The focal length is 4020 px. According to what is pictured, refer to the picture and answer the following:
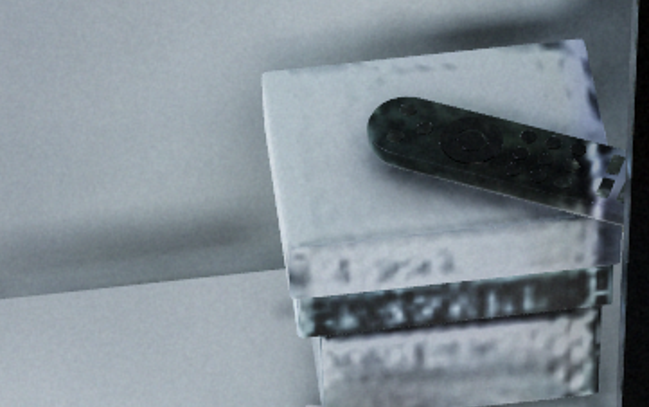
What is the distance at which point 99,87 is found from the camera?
193.1cm

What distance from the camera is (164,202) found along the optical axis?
199.7 cm

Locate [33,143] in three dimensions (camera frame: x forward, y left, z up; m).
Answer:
(1.952, 0.141, 0.029)

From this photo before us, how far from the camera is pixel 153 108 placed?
1.947 meters

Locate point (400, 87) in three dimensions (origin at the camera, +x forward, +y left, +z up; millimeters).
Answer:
(1892, -35, 55)

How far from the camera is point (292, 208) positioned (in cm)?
184.3

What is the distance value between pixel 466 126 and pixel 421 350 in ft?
0.394

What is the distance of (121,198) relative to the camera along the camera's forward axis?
6.529 ft

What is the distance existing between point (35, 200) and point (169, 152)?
72mm

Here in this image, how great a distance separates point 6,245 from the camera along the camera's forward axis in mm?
2002

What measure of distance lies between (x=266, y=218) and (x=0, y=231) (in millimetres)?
134

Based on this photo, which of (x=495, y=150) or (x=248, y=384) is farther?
(x=248, y=384)

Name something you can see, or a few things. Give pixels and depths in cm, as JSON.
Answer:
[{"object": "dark remote", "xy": [524, 171], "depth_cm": 183.3}]

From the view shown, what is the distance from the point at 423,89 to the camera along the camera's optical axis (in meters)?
1.891

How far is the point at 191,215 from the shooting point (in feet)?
6.583

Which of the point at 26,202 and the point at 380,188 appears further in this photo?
the point at 26,202

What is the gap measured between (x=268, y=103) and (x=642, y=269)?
0.233 meters
